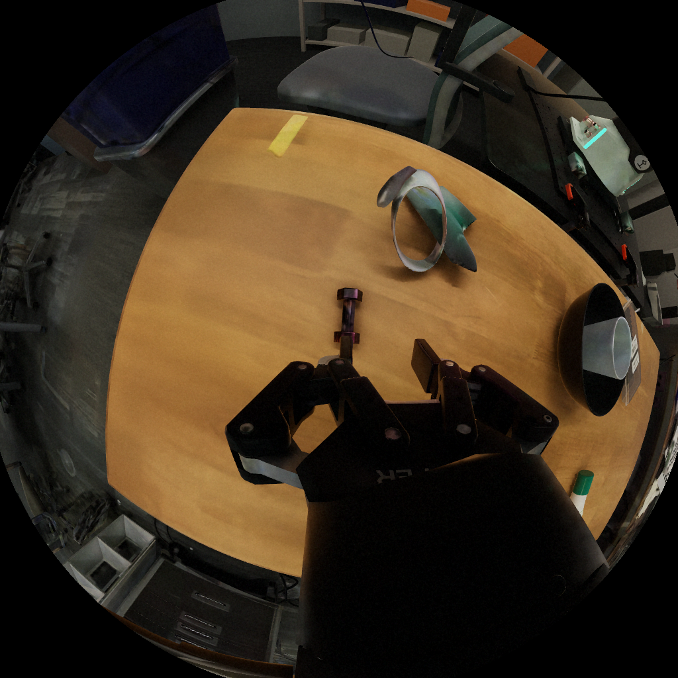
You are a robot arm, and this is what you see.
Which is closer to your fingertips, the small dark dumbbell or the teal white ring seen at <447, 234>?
small dark dumbbell
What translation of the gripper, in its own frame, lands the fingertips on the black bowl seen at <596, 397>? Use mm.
338 to the right, then 84 down, then 6 forward
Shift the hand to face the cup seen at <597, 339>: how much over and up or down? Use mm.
280 to the right, then 3 up
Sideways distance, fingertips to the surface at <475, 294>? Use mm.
115 to the right
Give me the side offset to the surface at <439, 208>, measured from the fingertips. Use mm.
71 to the right
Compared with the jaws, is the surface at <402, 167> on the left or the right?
right
